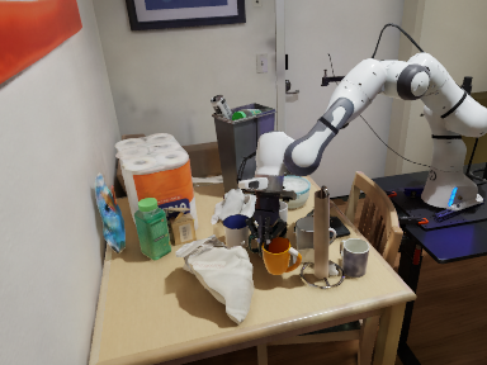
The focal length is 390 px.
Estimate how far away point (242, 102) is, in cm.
244.7
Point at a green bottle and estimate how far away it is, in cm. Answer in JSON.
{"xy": [156, 233], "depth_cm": 125.4}
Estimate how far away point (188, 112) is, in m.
2.39
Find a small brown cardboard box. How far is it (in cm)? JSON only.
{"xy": [181, 228], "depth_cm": 134.4}
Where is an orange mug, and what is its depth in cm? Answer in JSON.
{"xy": [279, 250], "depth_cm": 118.7}
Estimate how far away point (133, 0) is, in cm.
204.2
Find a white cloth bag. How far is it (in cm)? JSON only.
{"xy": [206, 262], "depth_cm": 106.5}
